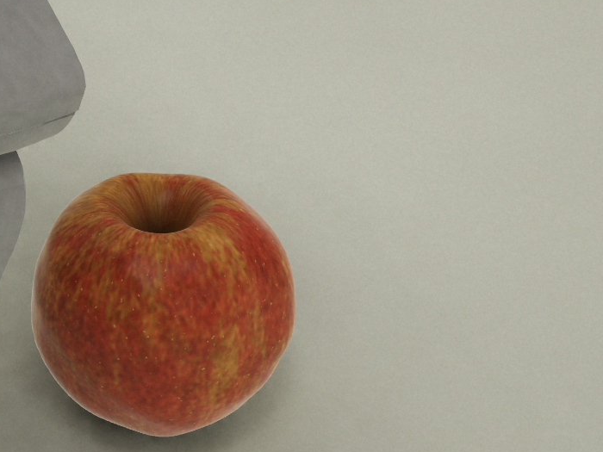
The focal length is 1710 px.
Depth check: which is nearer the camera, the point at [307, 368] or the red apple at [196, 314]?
The red apple at [196, 314] is the nearer one.
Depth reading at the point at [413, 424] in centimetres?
That's 52.8 centimetres.
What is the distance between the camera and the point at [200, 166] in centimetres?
61.0 centimetres or so.
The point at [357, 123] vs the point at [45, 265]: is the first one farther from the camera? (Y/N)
Y
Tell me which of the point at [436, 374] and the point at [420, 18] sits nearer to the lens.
Looks like the point at [436, 374].
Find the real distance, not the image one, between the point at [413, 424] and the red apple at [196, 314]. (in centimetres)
Somewhere around 9.6 centimetres.
